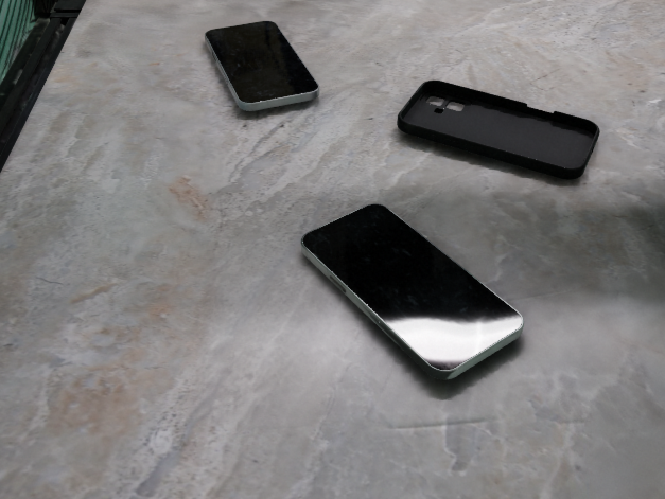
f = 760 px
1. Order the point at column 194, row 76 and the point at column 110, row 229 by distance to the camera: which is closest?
The point at column 110, row 229 is nearer the lens.
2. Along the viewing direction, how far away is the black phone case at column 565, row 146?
Around 59.2cm.
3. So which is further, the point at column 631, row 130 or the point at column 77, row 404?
I think the point at column 631, row 130.
